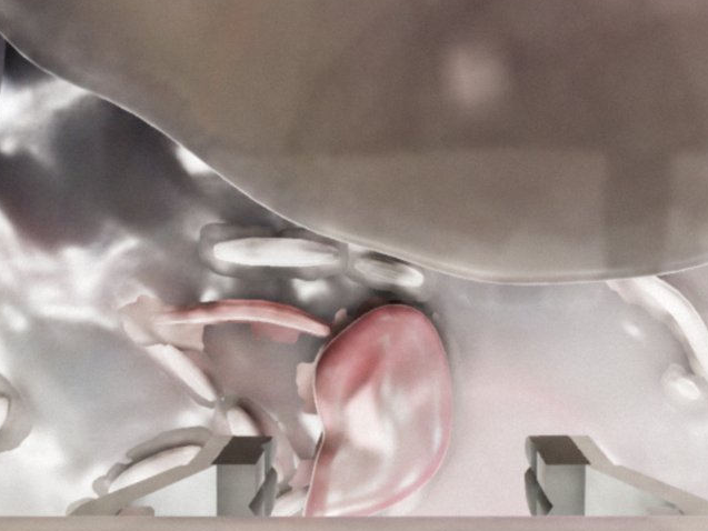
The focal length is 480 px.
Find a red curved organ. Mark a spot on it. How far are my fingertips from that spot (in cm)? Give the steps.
Where the fingertips would meet: pixel (401, 461), depth ≈ 12.0 cm
Red curved organ: pixel (406, 380), depth ≈ 15.3 cm
Forward = object depth - fingertip depth = 15.3 - 12.0 = 3.3 cm
Right of the fingertips ≈ 0.1 cm
Down from the fingertips ≈ -1.0 cm
Total distance = √(forward² + right² + down²) = √(3.3² + 0.1² + (-1.0)²) = 3.4 cm
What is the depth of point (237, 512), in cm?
10.1
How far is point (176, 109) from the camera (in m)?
0.10
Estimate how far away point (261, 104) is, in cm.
10.4
